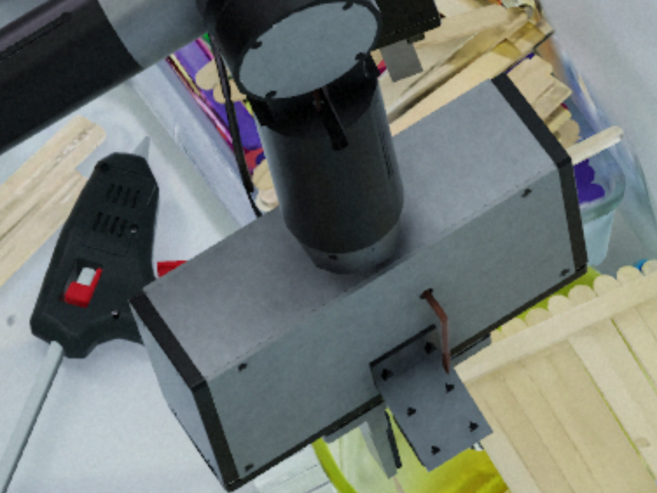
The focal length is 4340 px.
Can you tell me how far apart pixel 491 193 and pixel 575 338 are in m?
0.197

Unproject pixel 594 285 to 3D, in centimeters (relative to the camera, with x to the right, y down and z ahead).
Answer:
(10.3, 1.5, 167.6)

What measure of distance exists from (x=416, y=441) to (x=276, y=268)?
92mm

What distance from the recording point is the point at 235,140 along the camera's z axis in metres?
1.752

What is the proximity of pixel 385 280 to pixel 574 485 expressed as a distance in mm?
189

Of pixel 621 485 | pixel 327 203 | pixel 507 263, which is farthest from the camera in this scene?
pixel 621 485

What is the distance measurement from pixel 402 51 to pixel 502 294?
0.748ft

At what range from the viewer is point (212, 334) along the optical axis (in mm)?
1465

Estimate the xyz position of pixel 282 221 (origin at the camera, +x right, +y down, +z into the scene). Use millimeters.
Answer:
(-16, -9, 1482)

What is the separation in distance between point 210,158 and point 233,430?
320mm

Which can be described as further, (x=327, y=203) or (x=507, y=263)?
(x=507, y=263)

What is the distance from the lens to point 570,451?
1636mm

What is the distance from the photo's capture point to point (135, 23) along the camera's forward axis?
137.1 cm

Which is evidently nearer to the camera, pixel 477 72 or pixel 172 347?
pixel 172 347

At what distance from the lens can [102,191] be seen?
180.1 centimetres

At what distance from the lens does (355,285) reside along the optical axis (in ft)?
4.812

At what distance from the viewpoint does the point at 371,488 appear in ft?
5.715

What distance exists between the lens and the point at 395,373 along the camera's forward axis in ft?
4.996

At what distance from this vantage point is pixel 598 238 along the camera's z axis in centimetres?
177.8

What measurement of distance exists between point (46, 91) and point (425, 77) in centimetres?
40.4

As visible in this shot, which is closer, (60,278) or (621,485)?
(621,485)

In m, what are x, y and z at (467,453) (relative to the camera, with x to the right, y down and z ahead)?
(0.056, 0.083, 1.749)

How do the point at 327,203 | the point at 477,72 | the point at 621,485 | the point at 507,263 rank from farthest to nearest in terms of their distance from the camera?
the point at 477,72
the point at 621,485
the point at 507,263
the point at 327,203
